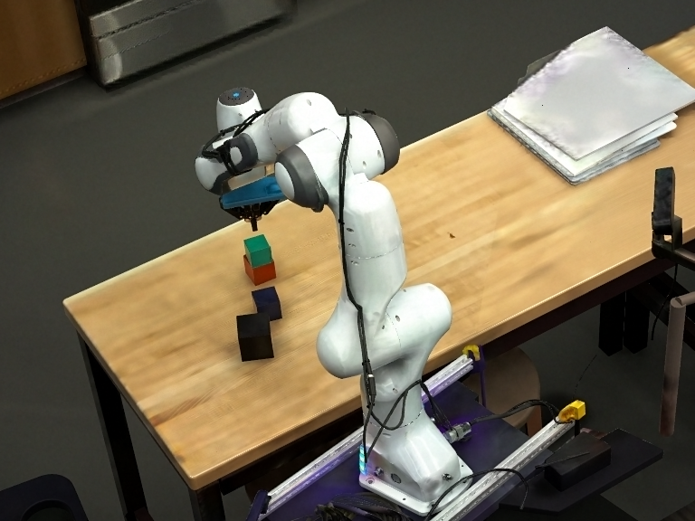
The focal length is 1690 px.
How far does the camera sit from the red block at pixel x=256, y=275?
Answer: about 3.55 metres
checking depth order, the spot at x=649, y=307 or the green block at pixel x=258, y=251 nearer the camera?
Answer: the green block at pixel x=258, y=251
Let me know the depth of the white slab at pixel x=651, y=136.
Answer: about 3.81 metres
farther from camera: the spot at x=386, y=393 or the dark blue block at pixel x=260, y=301?
Answer: the dark blue block at pixel x=260, y=301
Report the depth value at the black block at pixel x=260, y=333.
Answer: about 3.37 metres
Give me the range from the camera to the spot at x=600, y=31.
Answer: about 4.09 metres
The spot at x=24, y=486 is how far from the camera?
Answer: about 3.83 metres
